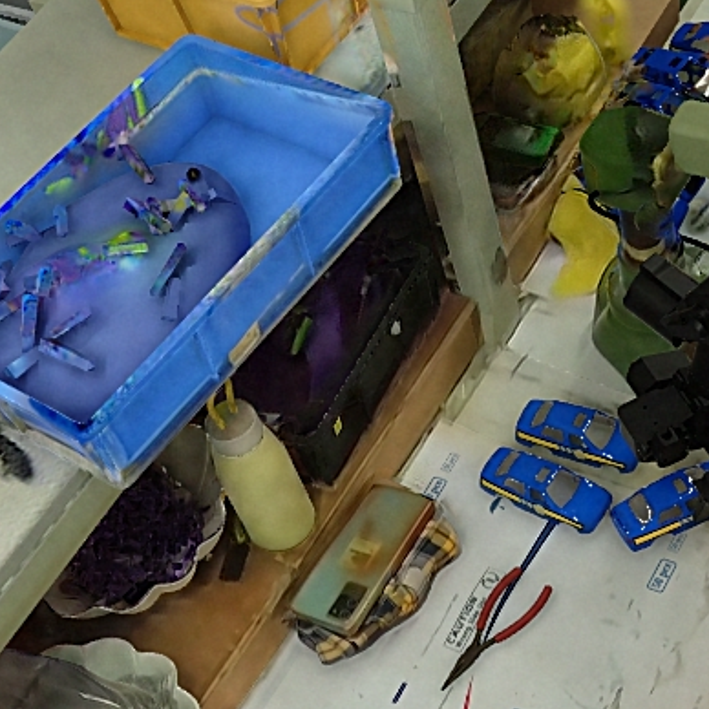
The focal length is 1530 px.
Point column 152, row 399 and the blue tray at column 229, row 97: which of them is farther from the lens?
The blue tray at column 229, row 97

Now find how far the blue tray at column 229, row 97 is from point column 152, row 399. (in m)
0.35 metres

Tell me the distance between the camera and point column 669, row 165. (in m)
1.39 metres

closer to camera: point column 114, row 318 or point column 227, row 119?
Point column 114, row 318

